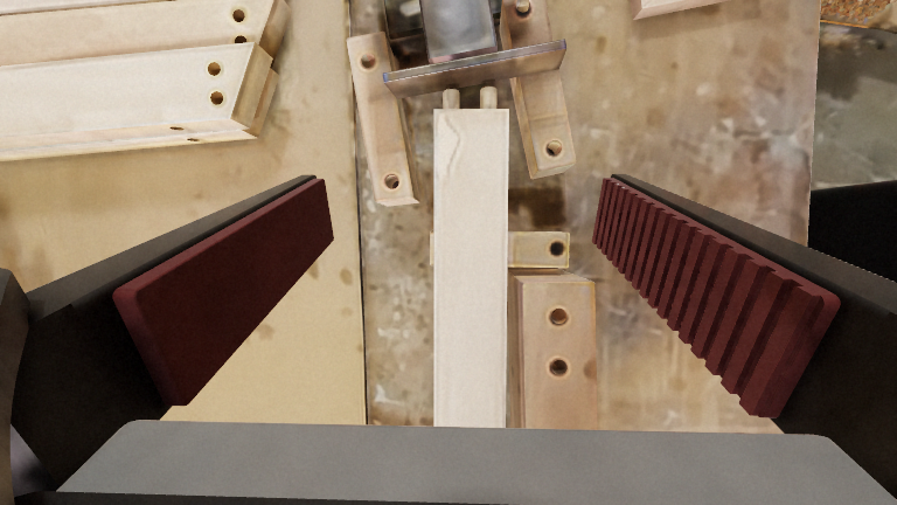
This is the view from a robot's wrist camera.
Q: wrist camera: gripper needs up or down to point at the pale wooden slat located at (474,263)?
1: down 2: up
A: 1
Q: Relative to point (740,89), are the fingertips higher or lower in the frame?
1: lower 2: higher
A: 1
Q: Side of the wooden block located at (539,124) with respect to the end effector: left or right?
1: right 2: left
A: 1
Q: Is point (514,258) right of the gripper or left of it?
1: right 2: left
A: 1
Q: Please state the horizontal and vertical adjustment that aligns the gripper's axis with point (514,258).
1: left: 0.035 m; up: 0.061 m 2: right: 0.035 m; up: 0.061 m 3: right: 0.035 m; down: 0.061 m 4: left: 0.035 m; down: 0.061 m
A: 3
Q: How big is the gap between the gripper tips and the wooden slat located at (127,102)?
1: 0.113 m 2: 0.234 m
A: 2
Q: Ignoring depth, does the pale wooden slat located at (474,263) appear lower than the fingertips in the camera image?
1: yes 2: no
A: 1
